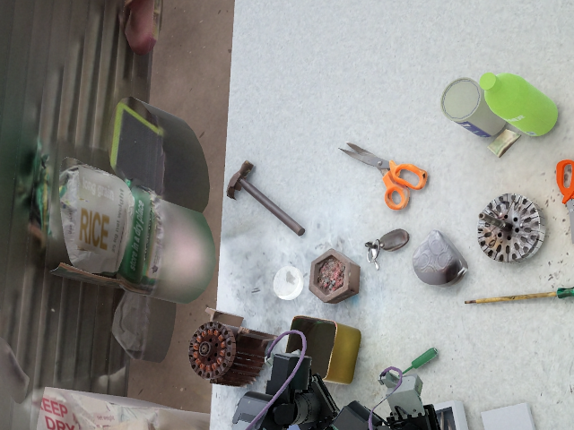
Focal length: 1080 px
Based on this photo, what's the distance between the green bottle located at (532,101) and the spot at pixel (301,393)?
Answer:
Straight line: 0.68 m.
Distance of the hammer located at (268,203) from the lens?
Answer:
The camera is 2.43 m from the hammer located at (268,203).
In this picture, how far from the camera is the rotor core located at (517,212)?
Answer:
Depth: 2.04 m.
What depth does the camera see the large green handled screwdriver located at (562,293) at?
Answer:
That's 1.96 m.
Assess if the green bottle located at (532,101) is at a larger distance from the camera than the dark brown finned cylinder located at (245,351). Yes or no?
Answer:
No.
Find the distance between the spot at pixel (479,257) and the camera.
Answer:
Looks like 2.10 m.
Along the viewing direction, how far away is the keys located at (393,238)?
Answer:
Around 2.22 m.
